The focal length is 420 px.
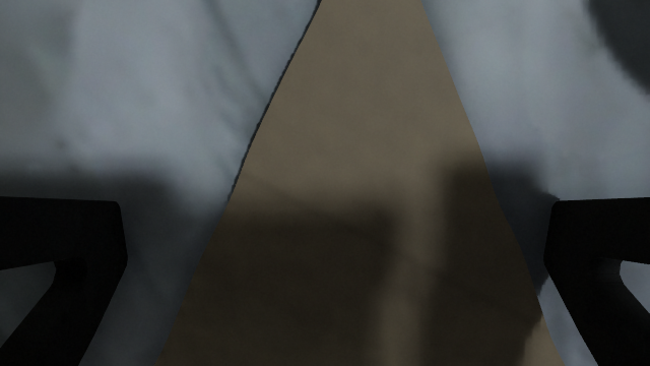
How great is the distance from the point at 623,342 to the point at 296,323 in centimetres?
6.0

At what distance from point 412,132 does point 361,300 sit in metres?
0.038

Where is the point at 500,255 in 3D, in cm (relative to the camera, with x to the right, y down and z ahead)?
(3.6, 1.5, 8.8)

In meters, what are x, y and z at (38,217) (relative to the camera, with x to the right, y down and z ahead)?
(-0.043, 0.005, 0.063)

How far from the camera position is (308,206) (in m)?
0.085

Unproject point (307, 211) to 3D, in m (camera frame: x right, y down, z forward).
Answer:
(-0.004, 0.006, 0.086)

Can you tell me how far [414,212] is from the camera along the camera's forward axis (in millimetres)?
86

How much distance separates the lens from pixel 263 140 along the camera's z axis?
8.1cm

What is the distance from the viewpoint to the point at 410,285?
0.091 meters

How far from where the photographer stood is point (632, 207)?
6.5cm

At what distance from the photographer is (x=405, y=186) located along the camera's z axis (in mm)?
84

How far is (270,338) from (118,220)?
4.1cm

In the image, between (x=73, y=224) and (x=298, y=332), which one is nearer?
(x=73, y=224)

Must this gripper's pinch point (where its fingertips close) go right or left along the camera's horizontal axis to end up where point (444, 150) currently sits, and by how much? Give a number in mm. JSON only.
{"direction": "right", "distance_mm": 21}

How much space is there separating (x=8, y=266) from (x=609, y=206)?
91 millimetres

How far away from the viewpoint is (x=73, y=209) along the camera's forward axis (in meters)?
0.071

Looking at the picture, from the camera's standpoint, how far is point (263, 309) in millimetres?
93

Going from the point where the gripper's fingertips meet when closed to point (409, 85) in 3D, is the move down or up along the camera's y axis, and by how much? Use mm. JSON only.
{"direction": "up", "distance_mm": 28}

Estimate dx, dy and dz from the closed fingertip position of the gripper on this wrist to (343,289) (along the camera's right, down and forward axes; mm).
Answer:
(2, 12, 1)

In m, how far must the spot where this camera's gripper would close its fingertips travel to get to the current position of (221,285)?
0.027

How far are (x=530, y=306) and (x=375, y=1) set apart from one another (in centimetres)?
7.1

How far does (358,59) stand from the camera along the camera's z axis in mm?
77

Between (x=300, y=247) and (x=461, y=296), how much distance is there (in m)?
0.036

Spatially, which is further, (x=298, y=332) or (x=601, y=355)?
(x=298, y=332)
